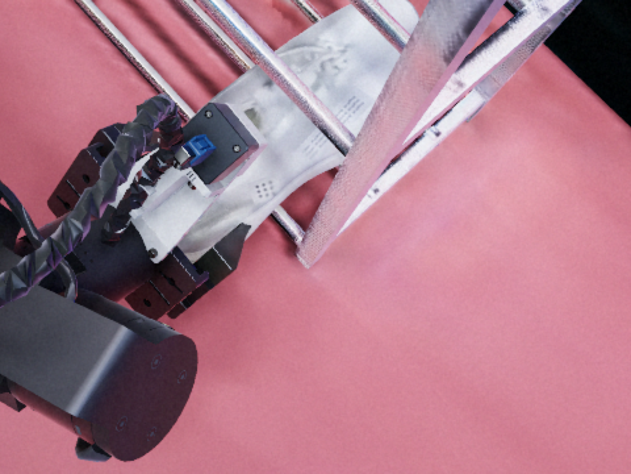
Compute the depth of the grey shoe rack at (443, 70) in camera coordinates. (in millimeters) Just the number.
202
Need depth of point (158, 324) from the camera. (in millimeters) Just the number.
255
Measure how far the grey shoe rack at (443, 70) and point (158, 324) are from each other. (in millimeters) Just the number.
155
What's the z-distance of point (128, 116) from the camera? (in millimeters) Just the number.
493
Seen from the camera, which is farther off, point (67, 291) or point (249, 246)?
point (249, 246)
